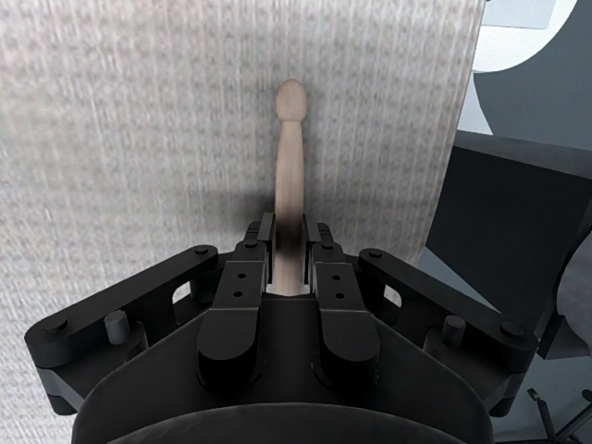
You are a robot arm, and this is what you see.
> how far away is the point at (x=323, y=258) from the point at (x=43, y=161)
A) 155 mm
B) 97 mm
A
> how far away is the point at (x=542, y=286) from the point at (x=478, y=4)
A) 217 mm
B) 915 mm
C) 446 mm
A
> how far away is the point at (x=62, y=127) from the point at (x=474, y=238)
A) 166 mm
B) 244 mm
C) 113 mm
D) 358 mm
D
